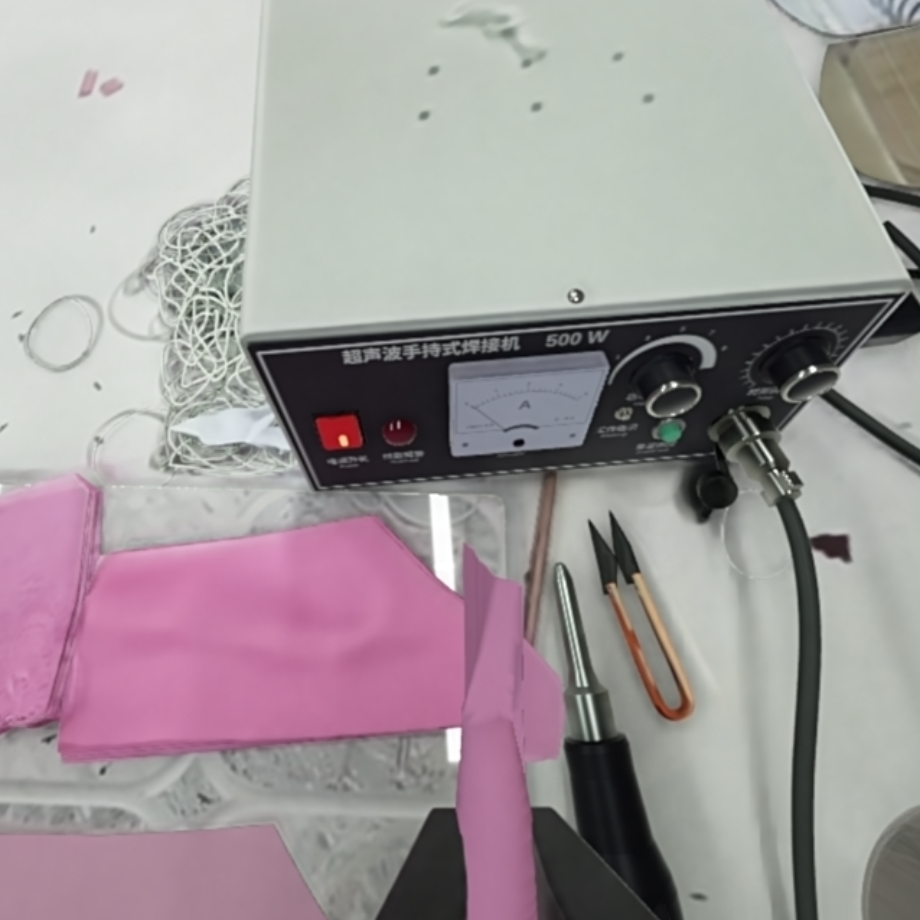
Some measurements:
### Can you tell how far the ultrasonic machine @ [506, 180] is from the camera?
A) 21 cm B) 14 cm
A)

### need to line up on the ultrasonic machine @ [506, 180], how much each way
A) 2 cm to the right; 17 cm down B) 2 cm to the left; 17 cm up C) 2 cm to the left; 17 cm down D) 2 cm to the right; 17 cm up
D)

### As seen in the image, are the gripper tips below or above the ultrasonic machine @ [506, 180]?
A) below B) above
A)

